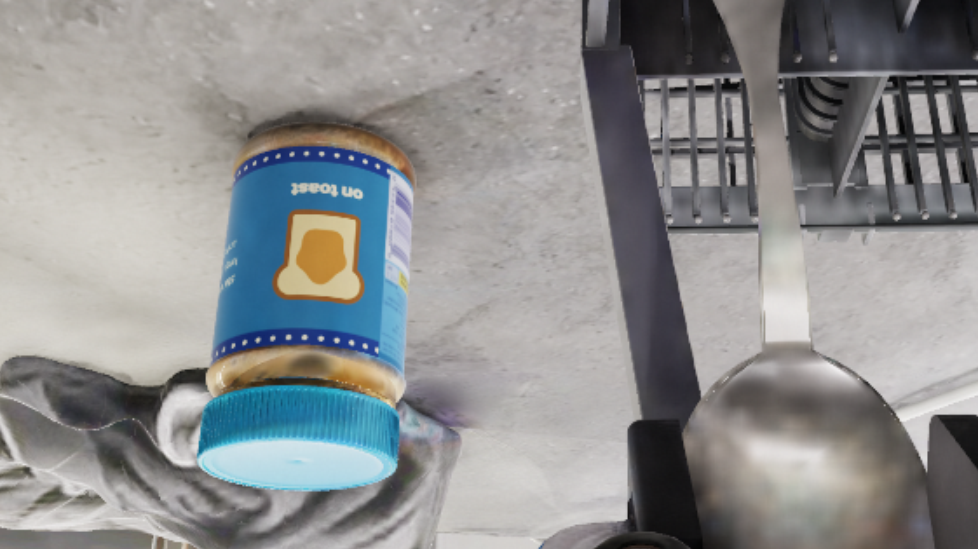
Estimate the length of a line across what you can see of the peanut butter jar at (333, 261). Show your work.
Real size ≈ 7.0 cm
Edge pixels: (223, 256), (409, 266)
Size in pixels = √((409 − 223)² + (266 − 256)²) = 186 px
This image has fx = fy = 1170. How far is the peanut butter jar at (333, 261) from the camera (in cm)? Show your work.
Distance = focal length × real size / size in pixels = 1170 × 7.0 / 186 = 44.0 cm
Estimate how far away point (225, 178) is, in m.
0.506
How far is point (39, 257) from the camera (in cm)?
56.9
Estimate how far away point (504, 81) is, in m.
0.445
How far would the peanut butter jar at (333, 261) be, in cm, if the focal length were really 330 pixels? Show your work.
Distance = focal length × real size / size in pixels = 330 × 7.0 / 186 = 12.4 cm
